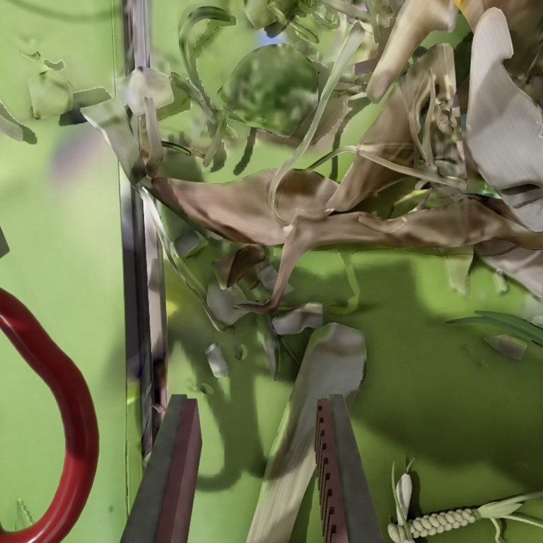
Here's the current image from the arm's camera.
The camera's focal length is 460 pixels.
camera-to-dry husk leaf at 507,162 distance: 263mm
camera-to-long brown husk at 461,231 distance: 246mm
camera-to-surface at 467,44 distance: 301mm
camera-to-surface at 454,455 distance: 279mm
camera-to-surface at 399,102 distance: 260mm
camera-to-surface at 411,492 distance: 268mm
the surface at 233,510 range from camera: 278mm
